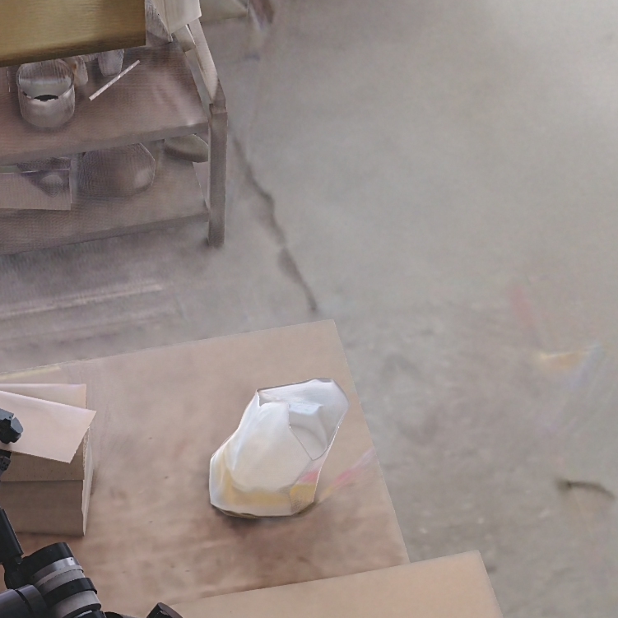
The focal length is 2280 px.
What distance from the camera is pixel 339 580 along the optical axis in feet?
14.560

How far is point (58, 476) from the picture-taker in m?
4.376

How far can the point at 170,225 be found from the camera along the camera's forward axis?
6.009 metres

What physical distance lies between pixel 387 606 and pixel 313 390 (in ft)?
1.509

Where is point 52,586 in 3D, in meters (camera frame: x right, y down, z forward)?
(-0.418, 0.451, 3.703)

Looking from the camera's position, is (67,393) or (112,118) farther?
(112,118)

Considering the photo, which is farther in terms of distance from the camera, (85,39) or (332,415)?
(85,39)

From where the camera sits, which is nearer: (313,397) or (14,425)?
(14,425)

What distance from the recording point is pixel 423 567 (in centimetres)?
446.5

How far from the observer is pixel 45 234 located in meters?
5.933

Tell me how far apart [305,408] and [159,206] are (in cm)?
157.3

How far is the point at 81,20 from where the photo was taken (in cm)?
549.5

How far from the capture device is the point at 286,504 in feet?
14.889

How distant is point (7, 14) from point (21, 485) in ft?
5.004

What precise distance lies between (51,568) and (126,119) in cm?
223.8

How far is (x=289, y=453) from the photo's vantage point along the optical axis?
4434 millimetres

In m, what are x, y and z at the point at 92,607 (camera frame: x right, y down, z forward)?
(-0.354, 0.489, 3.723)
